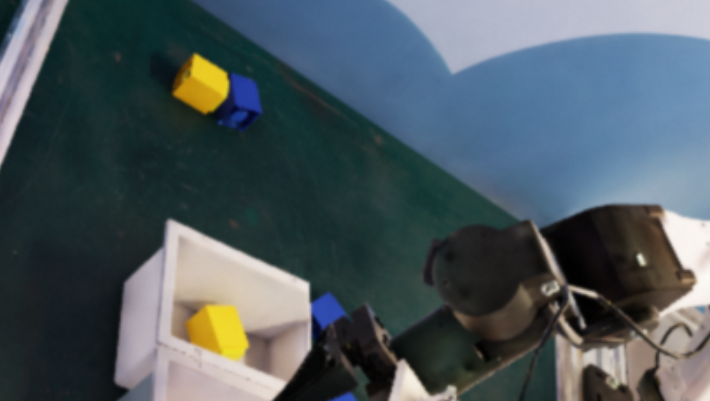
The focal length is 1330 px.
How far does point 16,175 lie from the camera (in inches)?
42.46

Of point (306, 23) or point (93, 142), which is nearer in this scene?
point (93, 142)

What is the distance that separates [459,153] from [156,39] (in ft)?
1.39

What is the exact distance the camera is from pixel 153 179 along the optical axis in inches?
46.54

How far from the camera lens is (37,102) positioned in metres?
1.14

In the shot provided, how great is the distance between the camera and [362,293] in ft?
4.23

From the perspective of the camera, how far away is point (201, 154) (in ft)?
4.08

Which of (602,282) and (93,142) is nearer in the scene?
(602,282)

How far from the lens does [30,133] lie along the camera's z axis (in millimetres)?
1114

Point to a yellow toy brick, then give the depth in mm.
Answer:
(198, 81), 1249 mm

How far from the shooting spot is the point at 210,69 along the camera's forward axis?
126.9 cm

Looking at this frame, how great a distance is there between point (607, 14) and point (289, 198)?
1.287 feet

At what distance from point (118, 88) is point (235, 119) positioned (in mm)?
126

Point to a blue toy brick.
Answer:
(240, 93)

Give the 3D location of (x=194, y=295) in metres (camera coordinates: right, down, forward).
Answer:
(-0.134, 0.079, 1.108)

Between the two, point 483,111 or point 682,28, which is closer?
point 682,28

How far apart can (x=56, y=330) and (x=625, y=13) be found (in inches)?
27.55

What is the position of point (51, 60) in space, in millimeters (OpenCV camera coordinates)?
(-271, -125, 1180)

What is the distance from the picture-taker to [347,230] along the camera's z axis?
4.350 feet
